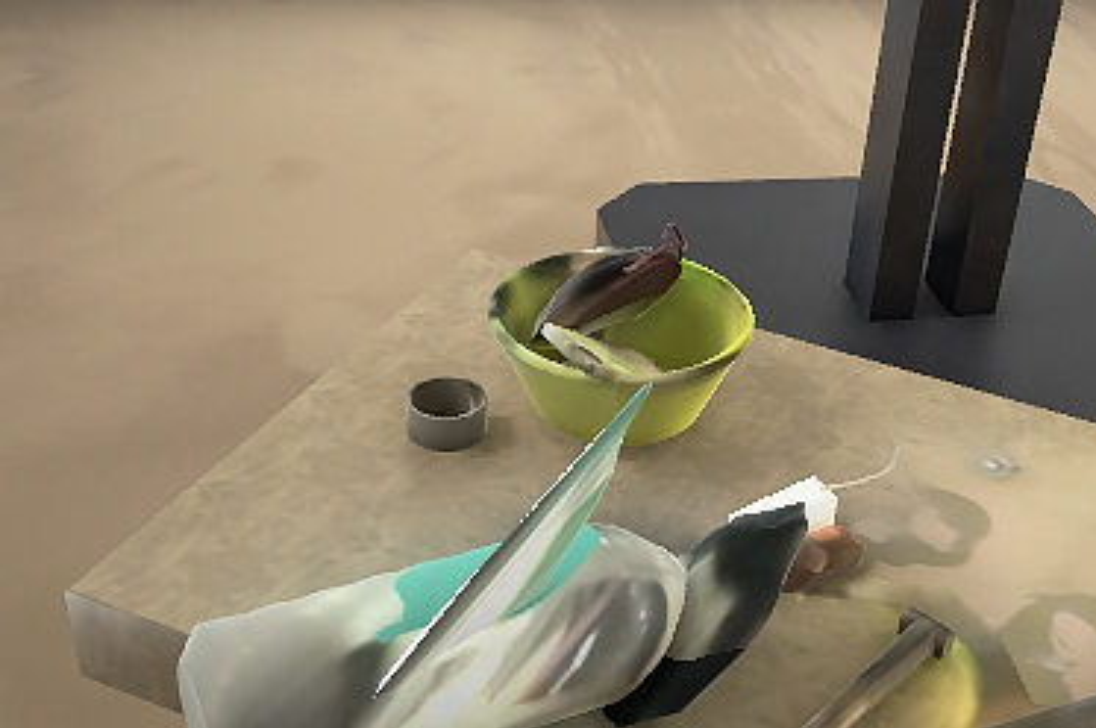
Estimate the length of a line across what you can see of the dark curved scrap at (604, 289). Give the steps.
True size ~ 4.8 cm
Edge pixels: (590, 261), (620, 322)
Apparent size = sqrt((620 - 590)**2 + (322 - 261)**2) = 68 px
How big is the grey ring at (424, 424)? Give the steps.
True size ~ 5.5 cm
Edge pixels: (405, 413), (487, 413)
Apparent size = 487 - 405 = 82 px
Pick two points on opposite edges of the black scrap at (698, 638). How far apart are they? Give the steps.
True size ~ 14.6 cm
Edge pixels: (654, 718), (772, 507)
Apparent size = sqrt((772 - 654)**2 + (718 - 507)**2) = 242 px
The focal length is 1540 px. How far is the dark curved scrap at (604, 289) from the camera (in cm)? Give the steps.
Distance = focal length * true size / apparent size = 1540 * 4.8 / 68 = 108.7 cm
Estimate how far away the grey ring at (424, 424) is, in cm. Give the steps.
Distance = focal length * true size / apparent size = 1540 * 5.5 / 82 = 103.3 cm
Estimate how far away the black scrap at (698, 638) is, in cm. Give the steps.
Distance = focal length * true size / apparent size = 1540 * 14.6 / 242 = 92.9 cm
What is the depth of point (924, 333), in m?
1.59
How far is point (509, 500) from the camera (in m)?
1.03
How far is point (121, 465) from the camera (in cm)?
168.5
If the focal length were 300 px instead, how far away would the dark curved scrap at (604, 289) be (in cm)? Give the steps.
Distance = focal length * true size / apparent size = 300 * 4.8 / 68 = 21.2 cm
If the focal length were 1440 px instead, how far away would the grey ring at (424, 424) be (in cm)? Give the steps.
Distance = focal length * true size / apparent size = 1440 * 5.5 / 82 = 96.6 cm
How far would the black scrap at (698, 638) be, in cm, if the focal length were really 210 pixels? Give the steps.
Distance = focal length * true size / apparent size = 210 * 14.6 / 242 = 12.7 cm
